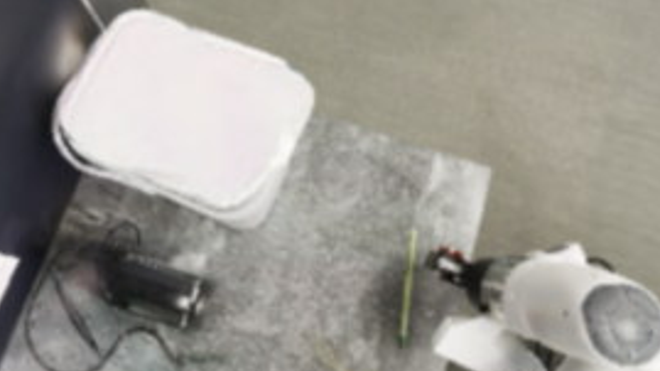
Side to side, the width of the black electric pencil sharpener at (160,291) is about 7.3 centimetres.
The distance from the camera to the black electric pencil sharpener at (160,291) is 68.0 centimetres.
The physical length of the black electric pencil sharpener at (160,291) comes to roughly 12.8 centimetres.
